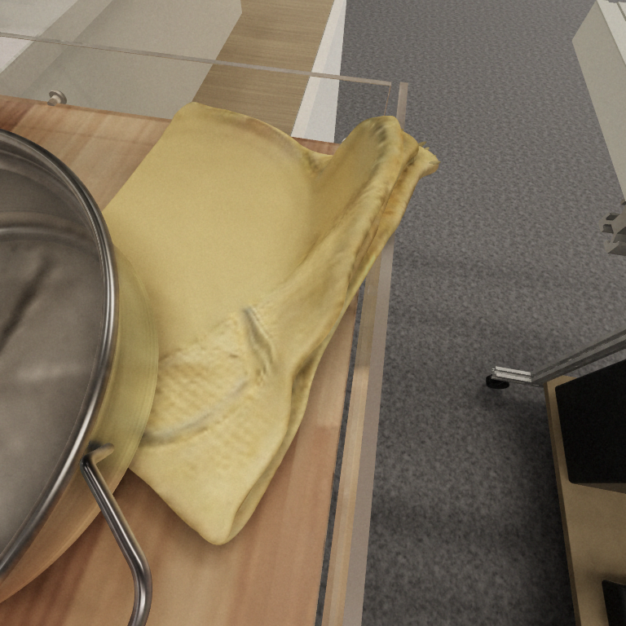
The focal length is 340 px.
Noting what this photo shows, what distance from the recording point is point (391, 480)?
61.8cm

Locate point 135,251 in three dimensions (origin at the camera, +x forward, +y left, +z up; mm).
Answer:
(96, 50, 18)

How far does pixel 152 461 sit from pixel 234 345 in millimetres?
30

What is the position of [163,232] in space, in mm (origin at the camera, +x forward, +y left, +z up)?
(100, 44, 24)

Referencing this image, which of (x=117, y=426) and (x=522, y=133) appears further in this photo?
(x=522, y=133)

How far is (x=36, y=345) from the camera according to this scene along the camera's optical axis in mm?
80

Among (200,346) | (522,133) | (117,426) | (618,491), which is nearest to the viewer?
(117,426)

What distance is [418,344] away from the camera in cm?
74.2

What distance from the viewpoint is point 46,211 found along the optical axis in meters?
0.085

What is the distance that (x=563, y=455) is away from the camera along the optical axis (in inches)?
22.17

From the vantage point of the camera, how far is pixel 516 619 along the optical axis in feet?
1.749

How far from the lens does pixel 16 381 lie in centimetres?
7.7

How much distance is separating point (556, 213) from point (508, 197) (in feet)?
0.432

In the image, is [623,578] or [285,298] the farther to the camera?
[623,578]

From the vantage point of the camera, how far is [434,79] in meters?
1.209

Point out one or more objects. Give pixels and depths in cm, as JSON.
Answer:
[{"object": "yellow cloth", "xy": [253, 240], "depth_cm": 10.0}]

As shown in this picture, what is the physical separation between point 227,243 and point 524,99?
58.64 inches

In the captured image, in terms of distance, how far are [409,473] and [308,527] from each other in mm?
632
